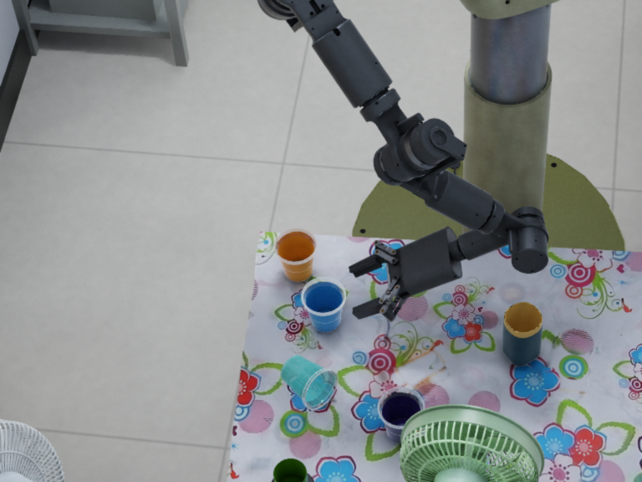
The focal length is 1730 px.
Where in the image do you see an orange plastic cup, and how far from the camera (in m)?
(292, 255), 3.153 m

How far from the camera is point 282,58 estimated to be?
4.447 m

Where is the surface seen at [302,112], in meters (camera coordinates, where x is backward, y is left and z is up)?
(-4.334, 0.047, 0.321)

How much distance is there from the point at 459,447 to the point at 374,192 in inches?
49.19

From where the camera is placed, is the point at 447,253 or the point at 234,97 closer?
the point at 447,253

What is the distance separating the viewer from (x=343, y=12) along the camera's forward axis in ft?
14.865

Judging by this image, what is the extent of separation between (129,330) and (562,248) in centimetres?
122.1

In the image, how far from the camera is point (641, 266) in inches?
122.41

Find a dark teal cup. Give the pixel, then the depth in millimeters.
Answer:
(521, 327), 3003 millimeters

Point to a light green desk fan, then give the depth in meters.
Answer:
(461, 426), 2.562 meters

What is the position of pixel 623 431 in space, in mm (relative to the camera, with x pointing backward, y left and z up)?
(-2912, -507, -319)

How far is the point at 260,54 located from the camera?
4458 millimetres

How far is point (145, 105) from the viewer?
437.9 centimetres

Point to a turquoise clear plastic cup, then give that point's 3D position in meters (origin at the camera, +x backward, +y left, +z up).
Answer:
[299,369], at (-2.949, 0.036, -0.218)

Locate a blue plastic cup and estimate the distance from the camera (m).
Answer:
(326, 293), 3.065 m

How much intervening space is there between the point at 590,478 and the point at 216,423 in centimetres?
116.5

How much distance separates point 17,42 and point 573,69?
140.4 cm

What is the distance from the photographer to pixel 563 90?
4327 millimetres

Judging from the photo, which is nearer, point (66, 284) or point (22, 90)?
point (66, 284)

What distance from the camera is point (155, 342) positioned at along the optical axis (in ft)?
12.959

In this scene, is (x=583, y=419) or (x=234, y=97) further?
(x=234, y=97)

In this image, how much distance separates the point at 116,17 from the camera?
4413 millimetres
